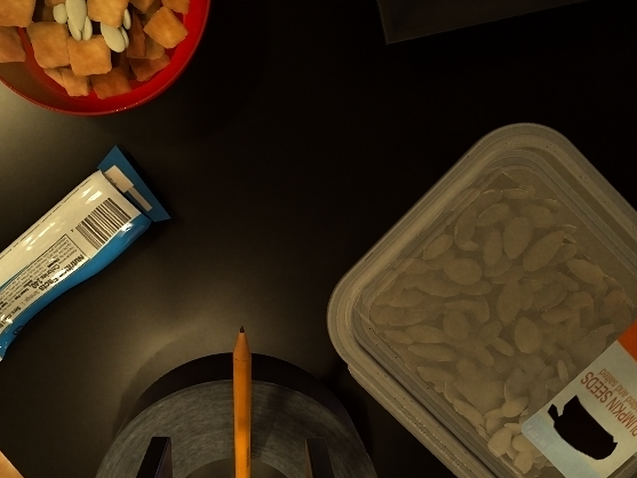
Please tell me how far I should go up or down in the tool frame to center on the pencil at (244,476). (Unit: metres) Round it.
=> It's 0.05 m down in the gripper's frame.
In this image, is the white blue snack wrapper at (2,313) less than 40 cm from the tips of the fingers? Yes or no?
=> yes
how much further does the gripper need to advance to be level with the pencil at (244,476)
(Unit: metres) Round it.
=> Close to 0.07 m.
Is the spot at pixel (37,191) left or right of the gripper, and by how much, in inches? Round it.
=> About 5 in left, I think.
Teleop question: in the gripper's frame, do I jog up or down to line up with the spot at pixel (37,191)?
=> It's up.
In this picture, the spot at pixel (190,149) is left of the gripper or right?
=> left
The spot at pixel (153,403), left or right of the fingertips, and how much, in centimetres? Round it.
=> Something like 4 cm left.
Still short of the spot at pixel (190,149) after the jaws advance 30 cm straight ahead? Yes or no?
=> no
